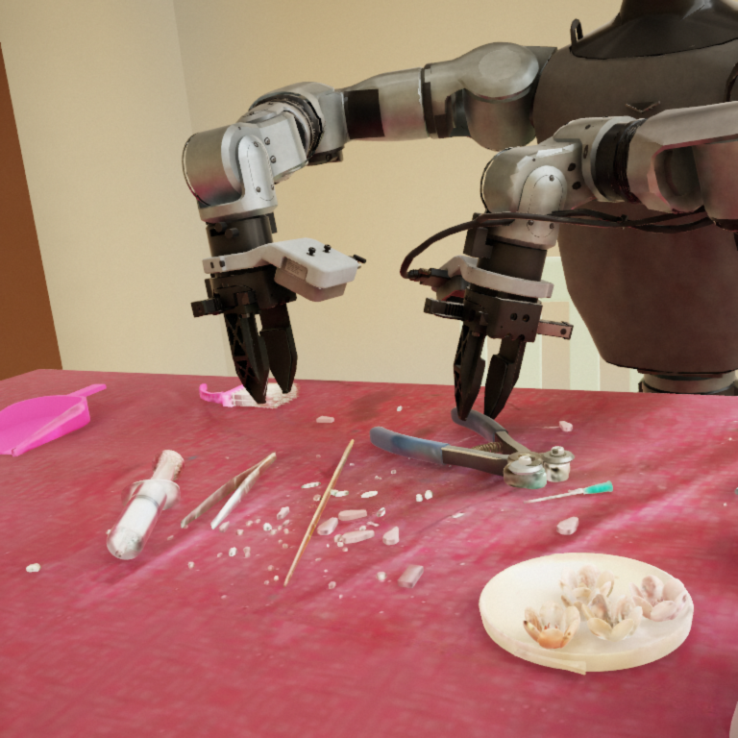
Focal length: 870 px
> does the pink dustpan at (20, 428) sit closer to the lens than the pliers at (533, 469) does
No.
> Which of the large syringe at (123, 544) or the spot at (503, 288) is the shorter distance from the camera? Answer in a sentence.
Out of the large syringe at (123, 544) and the spot at (503, 288), closest to the camera is the large syringe at (123, 544).
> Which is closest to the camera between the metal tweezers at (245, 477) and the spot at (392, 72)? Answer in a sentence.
Between the spot at (392, 72) and the metal tweezers at (245, 477), the nearer to the camera turns out to be the metal tweezers at (245, 477).
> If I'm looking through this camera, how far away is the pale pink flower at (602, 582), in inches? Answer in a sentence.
From the lens, the pale pink flower at (602, 582) is about 16.0 inches away.
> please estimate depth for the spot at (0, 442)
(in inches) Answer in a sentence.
The spot at (0, 442) lies at roughly 31.3 inches from the camera.
